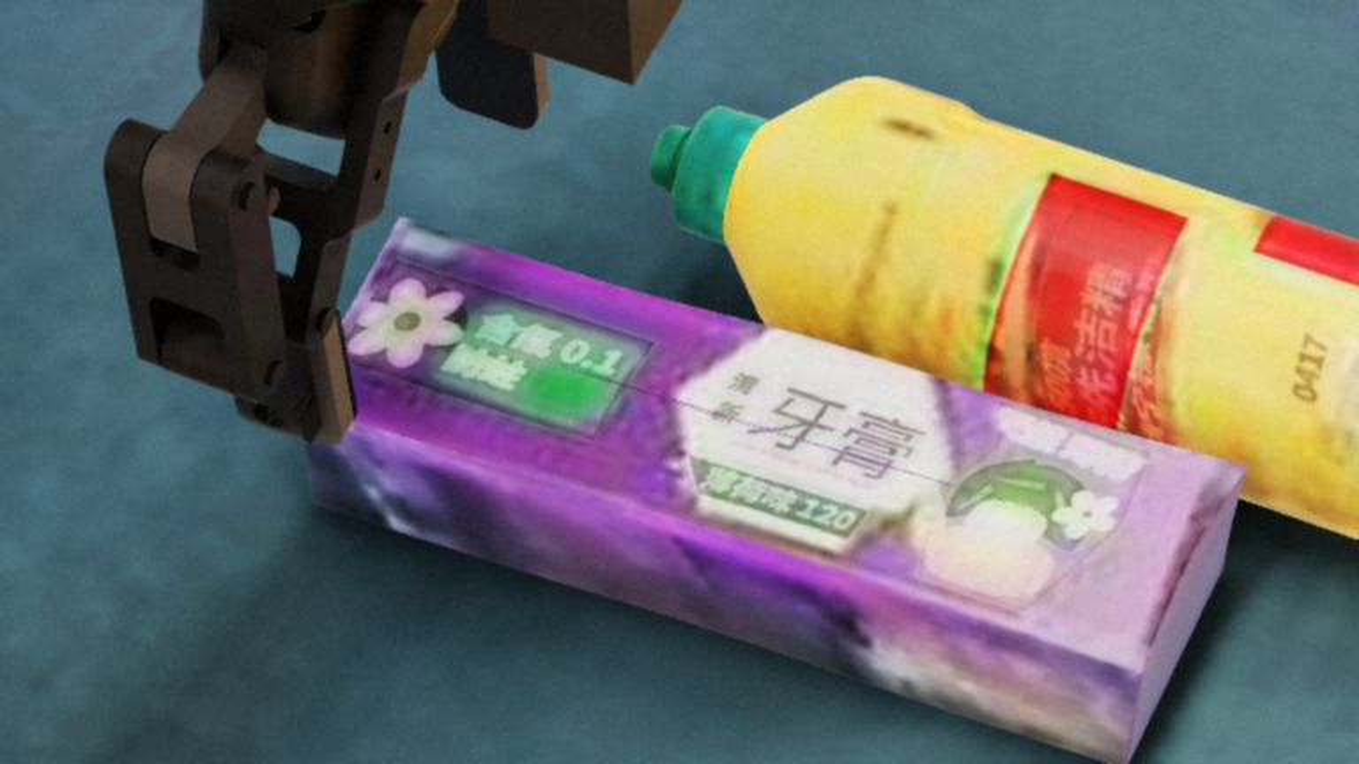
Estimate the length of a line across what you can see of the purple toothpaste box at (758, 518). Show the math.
Physical size ≈ 6.3 cm
Edge pixels: (722, 633), (815, 339)
Apparent size = √((815 − 722)² + (633 − 339)²) = 308 px
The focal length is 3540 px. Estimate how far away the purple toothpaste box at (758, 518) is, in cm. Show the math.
Depth = focal length × physical size ÷ apparent size = 3540 × 6.3 ÷ 308 = 72.4 cm
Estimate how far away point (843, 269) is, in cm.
72.9
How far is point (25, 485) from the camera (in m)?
0.76
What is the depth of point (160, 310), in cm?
62.8
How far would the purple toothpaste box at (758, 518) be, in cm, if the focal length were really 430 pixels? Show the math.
Depth = focal length × physical size ÷ apparent size = 430 × 6.3 ÷ 308 = 8.8 cm
